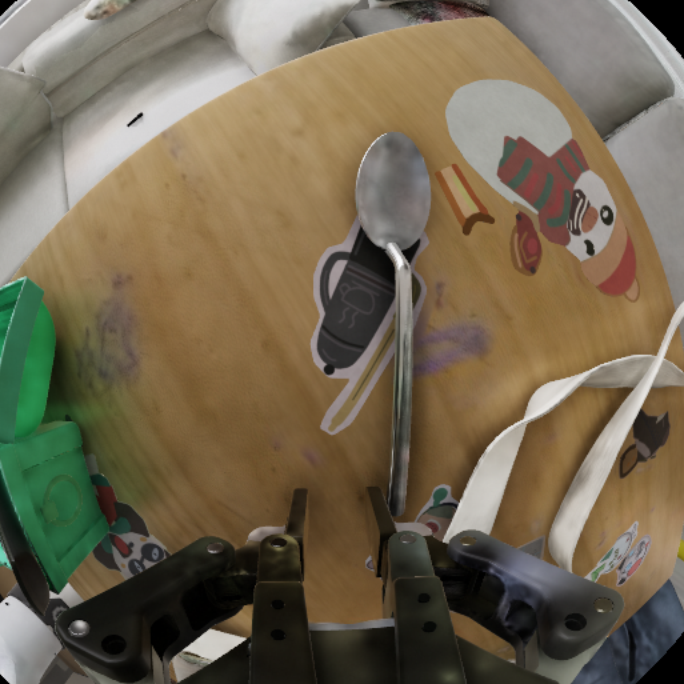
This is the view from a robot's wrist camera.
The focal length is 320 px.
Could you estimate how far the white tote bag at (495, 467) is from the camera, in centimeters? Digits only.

12.4

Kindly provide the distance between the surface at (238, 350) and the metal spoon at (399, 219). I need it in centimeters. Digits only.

8.7

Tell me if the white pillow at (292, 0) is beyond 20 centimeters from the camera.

Yes

